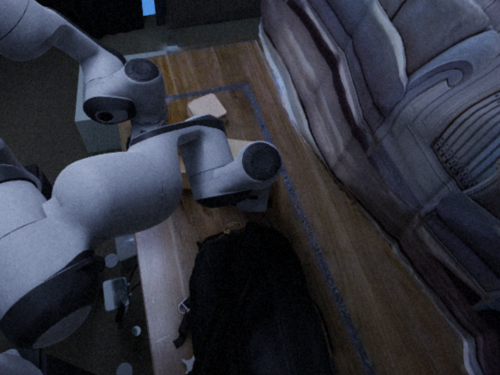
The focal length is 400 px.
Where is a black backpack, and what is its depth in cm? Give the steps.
Location: (232, 309)
Edges: (178, 305), (317, 305)
Span in the image = 317 - 178 = 139 px
True span: about 32.6 cm
Distance from the camera = focal length * true span / span in the image = 400 * 32.6 / 139 = 93.8 cm
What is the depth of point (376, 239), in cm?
105.7
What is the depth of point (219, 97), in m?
1.35
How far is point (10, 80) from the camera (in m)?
2.60
